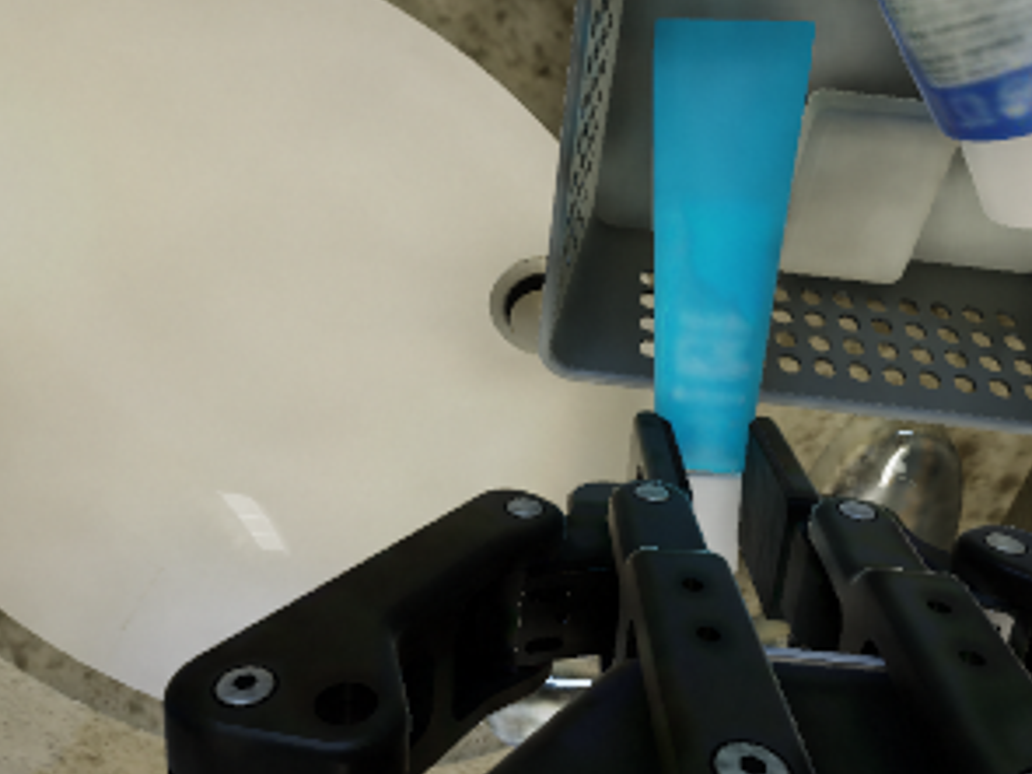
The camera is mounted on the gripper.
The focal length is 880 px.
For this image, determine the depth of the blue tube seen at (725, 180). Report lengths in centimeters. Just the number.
16.3
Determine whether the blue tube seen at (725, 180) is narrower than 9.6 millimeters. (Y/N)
N
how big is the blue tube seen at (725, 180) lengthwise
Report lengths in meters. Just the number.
0.085
